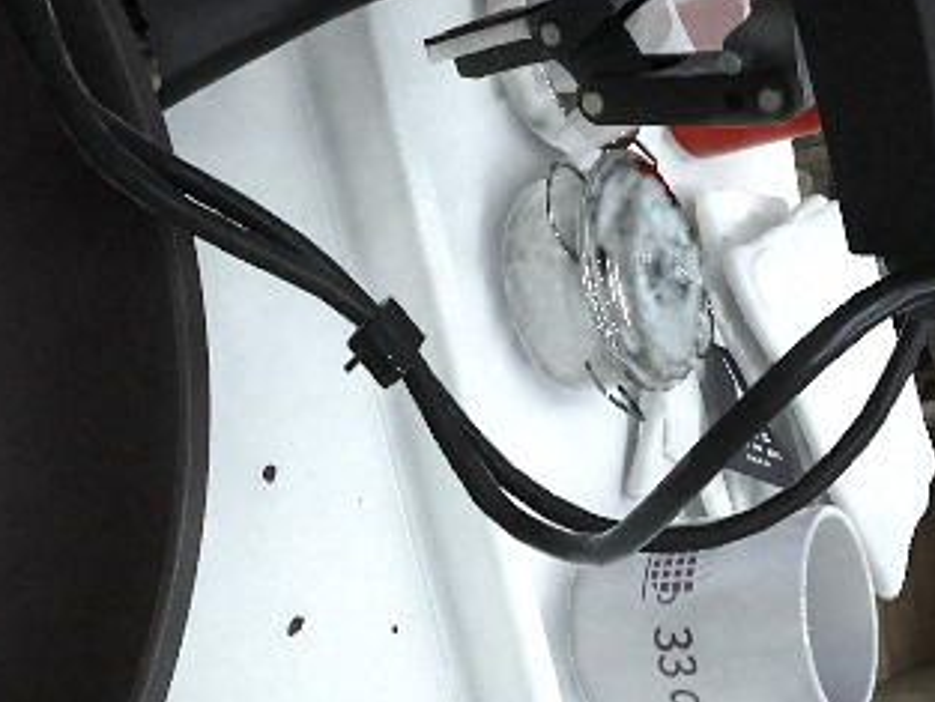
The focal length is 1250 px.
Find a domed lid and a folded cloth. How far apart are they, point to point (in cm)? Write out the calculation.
Domed lid: at (625, 198), depth ≈ 46.8 cm
Folded cloth: at (781, 291), depth ≈ 57.1 cm
Offset across the image ≈ 7.6 cm
Depth offset = 57.1 - 46.8 = 10.3 cm
Total distance = sqrt(offset across the image^2 + depth offset^2) = sqrt(7.6^2 + 10.3^2) = 12.8 cm
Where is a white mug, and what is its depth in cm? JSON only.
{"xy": [700, 667], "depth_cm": 45.4}
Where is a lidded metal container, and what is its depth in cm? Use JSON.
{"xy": [539, 285], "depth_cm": 46.6}
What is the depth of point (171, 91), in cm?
27.9
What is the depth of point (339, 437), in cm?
38.1
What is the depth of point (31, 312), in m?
0.27
